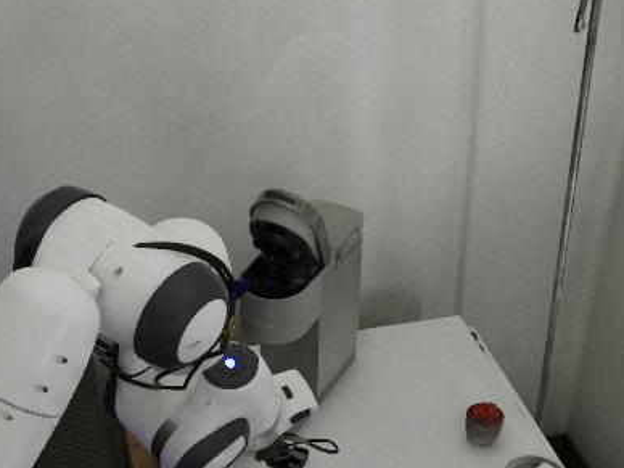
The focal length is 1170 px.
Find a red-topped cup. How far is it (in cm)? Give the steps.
Location: (481, 435)
Edges: (484, 402), (484, 449)
Size in the image = 449 - 402 = 47 px
Actual size ≈ 7.8 cm
Depth = focal length · actual size / size in the image = 1170 · 7.8 / 47 = 194.2 cm
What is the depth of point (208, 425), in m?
1.401
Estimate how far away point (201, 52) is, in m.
1.946
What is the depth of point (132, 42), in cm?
190.7
